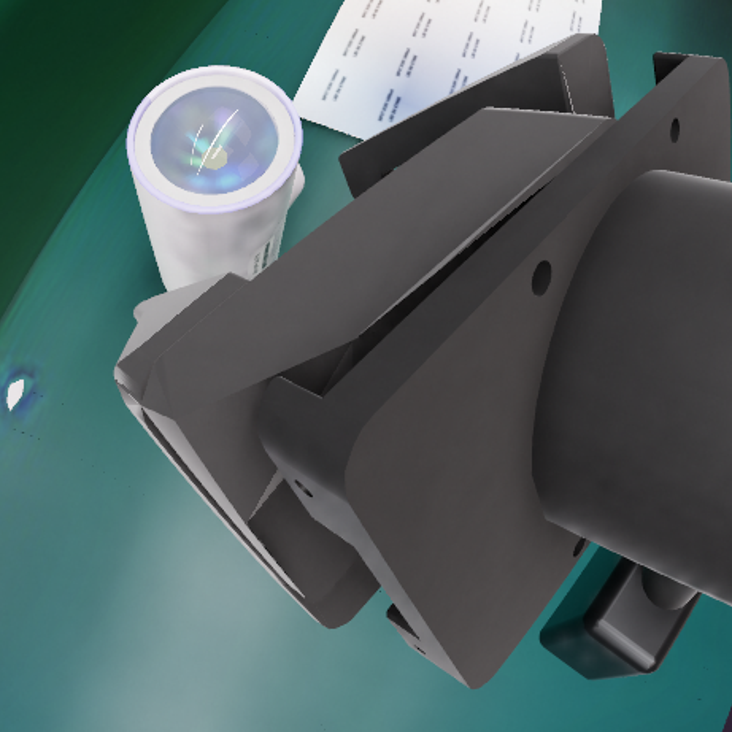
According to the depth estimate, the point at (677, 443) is 58 mm from the camera.
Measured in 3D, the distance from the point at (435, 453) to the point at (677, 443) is 25 mm.
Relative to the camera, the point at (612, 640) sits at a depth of 120 mm.
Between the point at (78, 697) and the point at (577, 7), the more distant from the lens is the point at (577, 7).
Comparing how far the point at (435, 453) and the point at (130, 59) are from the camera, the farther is the point at (130, 59).
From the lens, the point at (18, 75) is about 246 mm away.
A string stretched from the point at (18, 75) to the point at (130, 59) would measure 57 mm.
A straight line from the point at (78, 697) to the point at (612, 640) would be 196 mm long.
